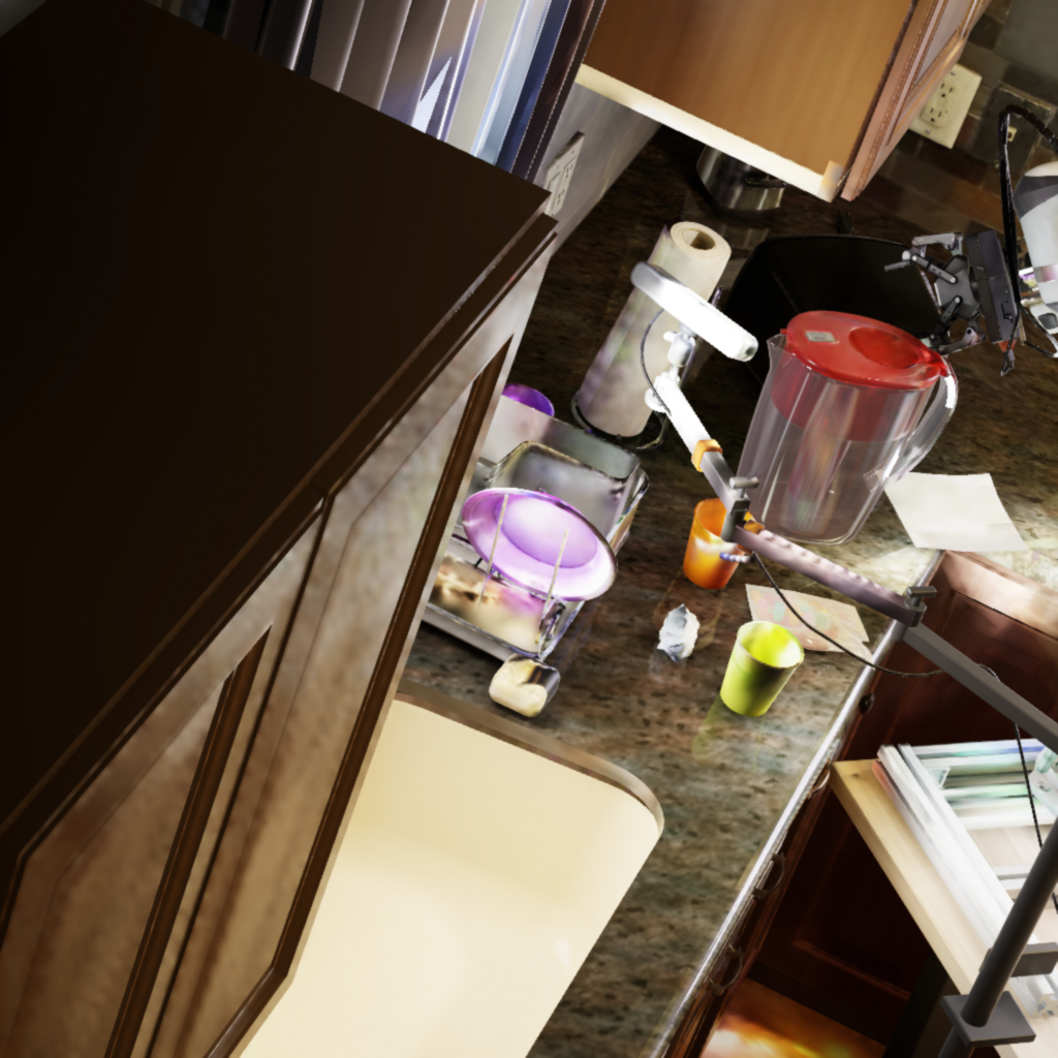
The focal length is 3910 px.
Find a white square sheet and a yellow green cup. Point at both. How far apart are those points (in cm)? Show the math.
White square sheet: at (916, 500), depth ≈ 490.6 cm
Yellow green cup: at (754, 692), depth ≈ 442.5 cm
Offset in the image plane ≈ 32.0 cm
Depth offset = 490.6 - 442.5 = 48.1 cm
Total distance = sqrt(offset in the image plane^2 + depth offset^2) = sqrt(32.0^2 + 48.1^2) = 57.8 cm
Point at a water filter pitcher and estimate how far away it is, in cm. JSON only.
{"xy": [796, 428], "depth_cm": 464.5}
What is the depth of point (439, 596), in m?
4.357
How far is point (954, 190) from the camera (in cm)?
541.8
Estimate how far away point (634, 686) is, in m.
4.437
